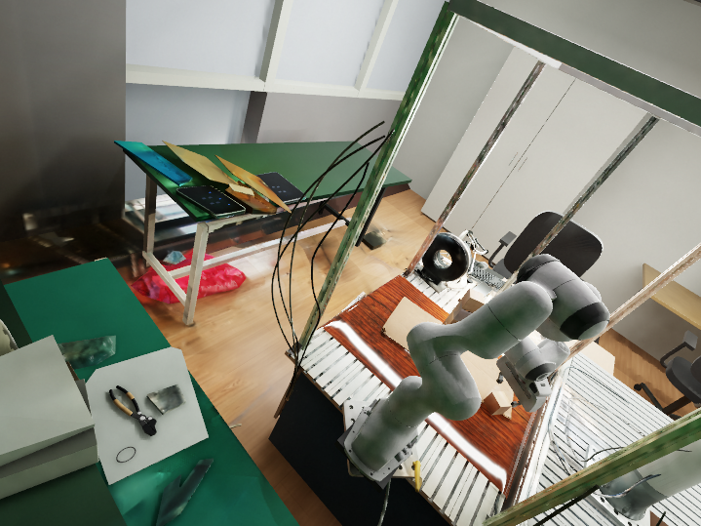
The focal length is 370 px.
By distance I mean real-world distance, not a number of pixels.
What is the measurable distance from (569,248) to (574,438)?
1414 mm

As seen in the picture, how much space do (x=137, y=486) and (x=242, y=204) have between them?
123.3 centimetres

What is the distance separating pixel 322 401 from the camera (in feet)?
4.332

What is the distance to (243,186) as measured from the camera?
1.802 metres

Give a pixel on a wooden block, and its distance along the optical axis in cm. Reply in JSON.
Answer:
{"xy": [497, 398], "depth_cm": 135.5}

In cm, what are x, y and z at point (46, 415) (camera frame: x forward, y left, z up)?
(52.3, 43.7, -21.8)

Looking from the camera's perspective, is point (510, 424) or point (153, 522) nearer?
point (153, 522)

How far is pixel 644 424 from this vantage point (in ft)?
5.099

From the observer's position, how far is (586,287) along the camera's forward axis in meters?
0.819

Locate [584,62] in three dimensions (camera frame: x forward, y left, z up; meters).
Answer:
(0.596, -0.373, 0.319)

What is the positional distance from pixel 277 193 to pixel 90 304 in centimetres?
106.6

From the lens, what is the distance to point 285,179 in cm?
212.8

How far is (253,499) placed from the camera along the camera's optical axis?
0.897 metres

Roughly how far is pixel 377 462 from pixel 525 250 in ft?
6.778

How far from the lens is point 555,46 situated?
2.006 ft

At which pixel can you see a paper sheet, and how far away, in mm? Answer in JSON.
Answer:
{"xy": [141, 380], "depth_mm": 1009}

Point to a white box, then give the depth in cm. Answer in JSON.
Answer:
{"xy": [81, 457], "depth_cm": 53.9}

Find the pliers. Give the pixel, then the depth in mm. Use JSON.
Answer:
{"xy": [147, 427], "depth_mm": 915}

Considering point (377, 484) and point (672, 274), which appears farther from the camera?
point (672, 274)

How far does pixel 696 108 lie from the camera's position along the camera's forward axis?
0.538m

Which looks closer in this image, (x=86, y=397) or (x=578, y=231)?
(x=86, y=397)
